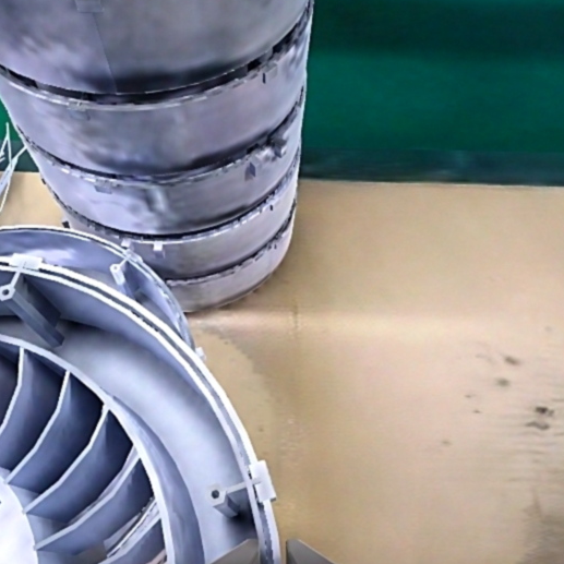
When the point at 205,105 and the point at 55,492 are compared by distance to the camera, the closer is the point at 55,492.
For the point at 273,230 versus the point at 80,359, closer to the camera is the point at 80,359.
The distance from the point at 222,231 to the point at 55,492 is 20 cm.
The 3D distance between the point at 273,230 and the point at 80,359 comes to 20 cm.
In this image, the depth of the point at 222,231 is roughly 29 cm.
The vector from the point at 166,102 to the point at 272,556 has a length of 17 cm.
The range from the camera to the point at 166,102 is 21 cm.
